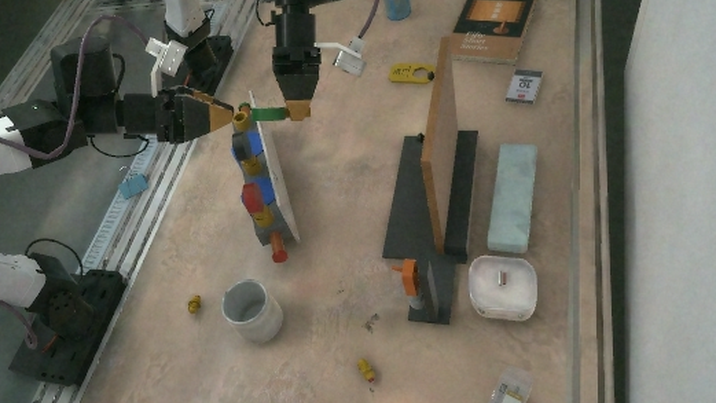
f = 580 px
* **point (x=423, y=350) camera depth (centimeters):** 82.4
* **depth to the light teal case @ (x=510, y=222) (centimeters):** 88.7
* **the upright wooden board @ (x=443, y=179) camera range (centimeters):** 84.0
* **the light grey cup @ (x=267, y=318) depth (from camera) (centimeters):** 84.0
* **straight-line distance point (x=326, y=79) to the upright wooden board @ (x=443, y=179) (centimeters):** 46.1
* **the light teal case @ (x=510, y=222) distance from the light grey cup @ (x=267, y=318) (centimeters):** 39.0
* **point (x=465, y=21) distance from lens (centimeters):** 119.1
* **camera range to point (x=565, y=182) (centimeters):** 94.0
